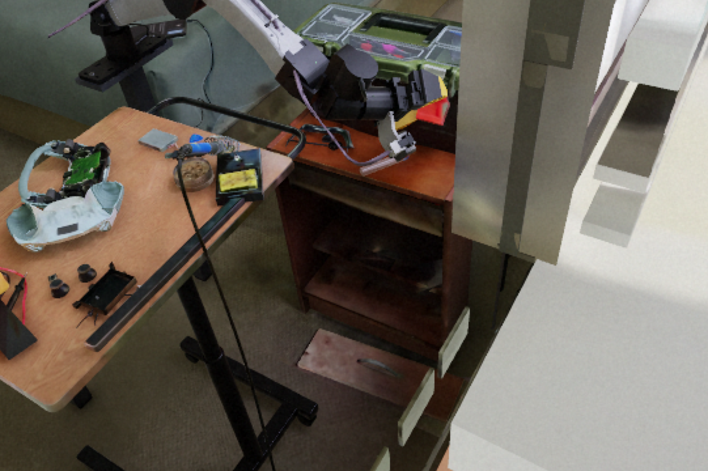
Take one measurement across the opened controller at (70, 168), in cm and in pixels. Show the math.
Physical size ~ 14.9 cm
Edge pixels: (18, 182), (109, 158)
Apparent size = sqrt((109 - 18)**2 + (182 - 158)**2) = 94 px
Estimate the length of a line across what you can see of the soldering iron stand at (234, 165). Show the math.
Physical size ~ 9.4 cm
Edge pixels: (231, 138), (239, 197)
Apparent size = sqrt((239 - 231)**2 + (197 - 138)**2) = 60 px
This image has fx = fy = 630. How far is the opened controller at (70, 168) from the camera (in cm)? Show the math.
Distance = focal length * physical size / apparent size = 630 * 14.9 / 94 = 99.9 cm
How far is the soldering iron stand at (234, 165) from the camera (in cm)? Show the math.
Distance = focal length * physical size / apparent size = 630 * 9.4 / 60 = 98.7 cm
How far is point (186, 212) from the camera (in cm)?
97.4
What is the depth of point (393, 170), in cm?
121.9
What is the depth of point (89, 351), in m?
0.796
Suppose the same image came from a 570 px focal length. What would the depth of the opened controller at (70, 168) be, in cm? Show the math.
Distance = focal length * physical size / apparent size = 570 * 14.9 / 94 = 90.4 cm
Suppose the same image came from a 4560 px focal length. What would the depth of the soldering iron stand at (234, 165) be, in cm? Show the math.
Distance = focal length * physical size / apparent size = 4560 * 9.4 / 60 = 714.4 cm
